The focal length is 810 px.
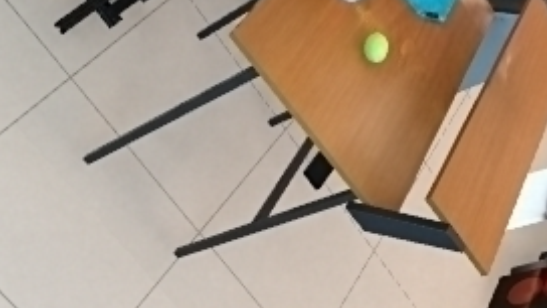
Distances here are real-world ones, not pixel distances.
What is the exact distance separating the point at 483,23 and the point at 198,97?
0.76 meters

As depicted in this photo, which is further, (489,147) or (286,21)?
(489,147)

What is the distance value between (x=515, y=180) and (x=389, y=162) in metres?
0.28

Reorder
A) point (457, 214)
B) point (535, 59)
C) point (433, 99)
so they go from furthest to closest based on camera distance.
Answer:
point (535, 59)
point (433, 99)
point (457, 214)

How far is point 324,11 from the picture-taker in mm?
1550

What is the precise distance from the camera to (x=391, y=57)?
1.66 meters

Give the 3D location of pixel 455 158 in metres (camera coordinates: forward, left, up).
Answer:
(1.493, -0.339, -0.006)

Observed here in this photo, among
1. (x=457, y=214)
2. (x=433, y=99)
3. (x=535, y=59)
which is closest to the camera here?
(x=457, y=214)

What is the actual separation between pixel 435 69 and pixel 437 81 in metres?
0.03

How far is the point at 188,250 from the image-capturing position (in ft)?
6.68

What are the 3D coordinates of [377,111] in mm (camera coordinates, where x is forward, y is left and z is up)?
(1576, -201, 82)

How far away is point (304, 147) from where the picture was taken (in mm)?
2055

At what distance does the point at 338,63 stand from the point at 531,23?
0.60 meters

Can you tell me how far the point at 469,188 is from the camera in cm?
149.8

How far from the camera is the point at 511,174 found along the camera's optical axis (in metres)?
1.62

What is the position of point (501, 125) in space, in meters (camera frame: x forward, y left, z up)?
(1.647, -0.469, 0.060)

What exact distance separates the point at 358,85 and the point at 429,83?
0.24 m

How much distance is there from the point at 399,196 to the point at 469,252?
183mm

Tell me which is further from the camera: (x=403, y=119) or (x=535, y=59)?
(x=535, y=59)

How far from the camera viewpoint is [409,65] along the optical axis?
169.8 centimetres

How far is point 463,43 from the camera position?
188.1 centimetres

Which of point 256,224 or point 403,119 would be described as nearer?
point 403,119

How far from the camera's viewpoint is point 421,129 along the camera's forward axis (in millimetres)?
1664
